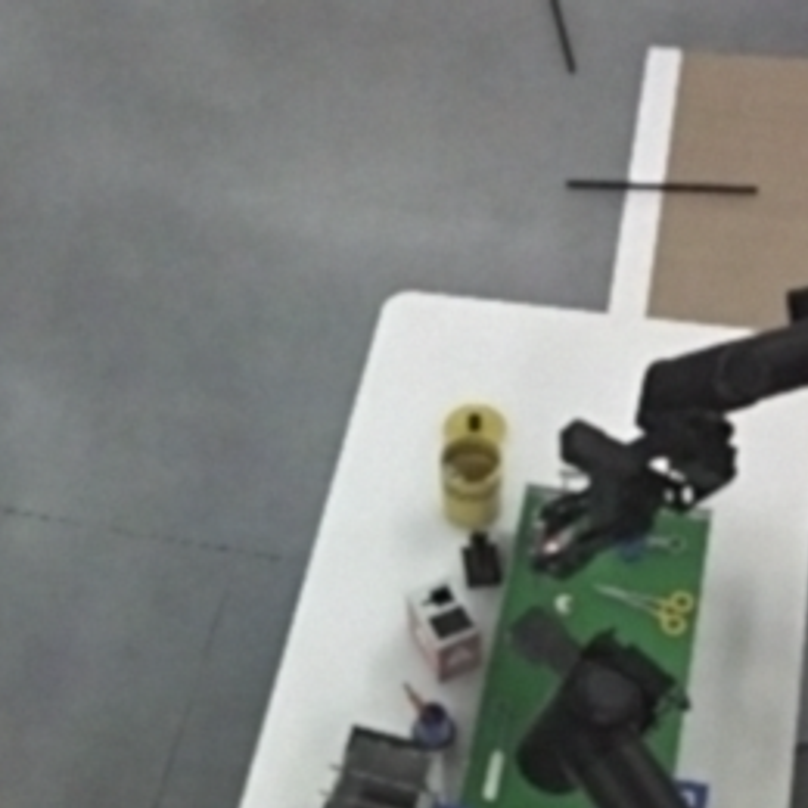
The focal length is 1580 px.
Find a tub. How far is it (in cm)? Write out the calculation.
Position in the image: (461, 501)
Edge pixels: (470, 432), (470, 531)
Size in the image = 531 − 432 = 99 px
True size ≈ 13.1 cm
Depth = focal length × true size ÷ size in the image = 1580 × 13.1 ÷ 99 = 209.1 cm
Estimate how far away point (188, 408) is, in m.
3.306
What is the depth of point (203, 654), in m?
2.983
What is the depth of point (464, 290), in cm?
340.1
